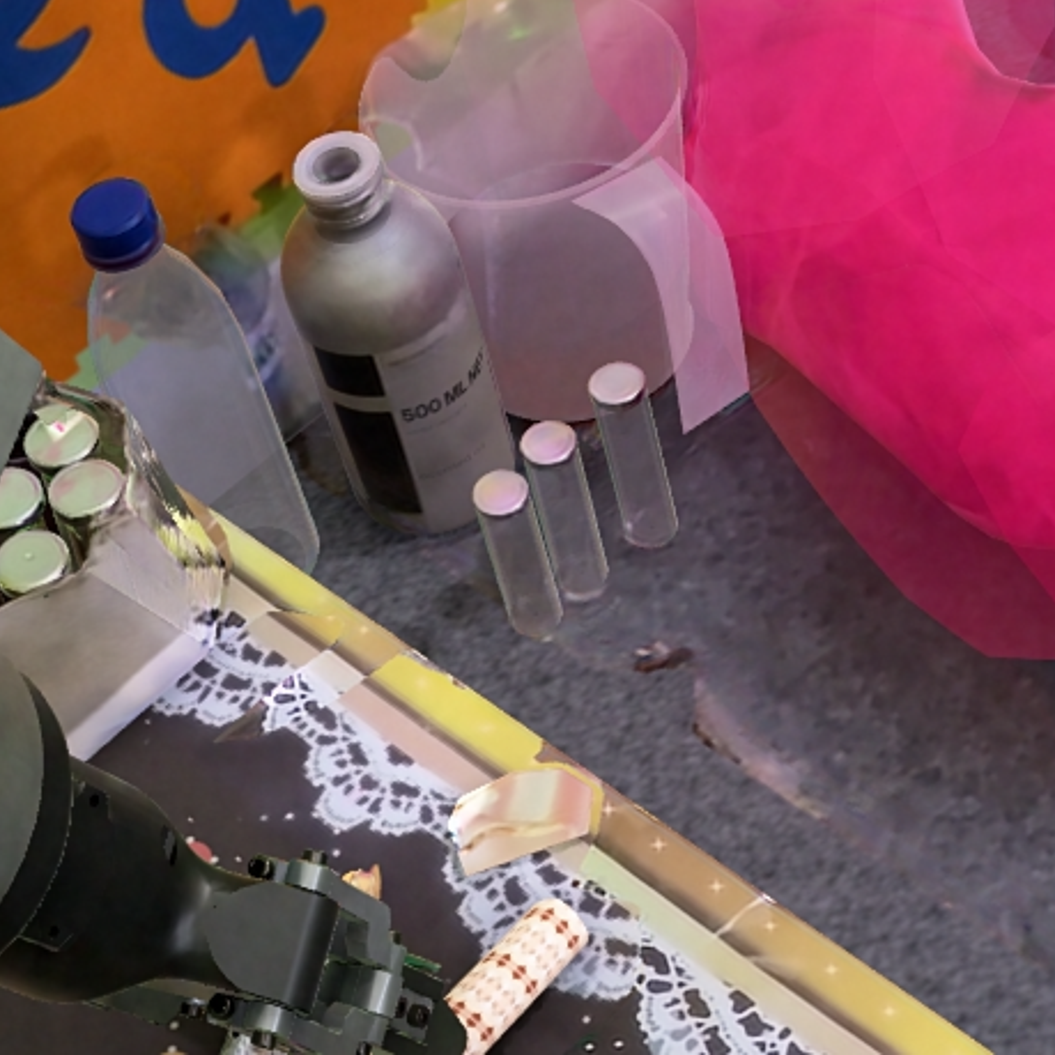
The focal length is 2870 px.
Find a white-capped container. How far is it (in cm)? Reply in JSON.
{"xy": [74, 447], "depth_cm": 81.9}
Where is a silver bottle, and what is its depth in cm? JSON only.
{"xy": [359, 237], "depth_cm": 111.5}
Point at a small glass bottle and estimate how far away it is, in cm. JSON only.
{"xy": [605, 389], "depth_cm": 113.0}
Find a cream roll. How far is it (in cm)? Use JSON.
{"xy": [509, 966], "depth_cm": 74.3}
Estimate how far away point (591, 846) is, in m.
0.798
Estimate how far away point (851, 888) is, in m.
1.060
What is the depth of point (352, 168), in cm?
111.9
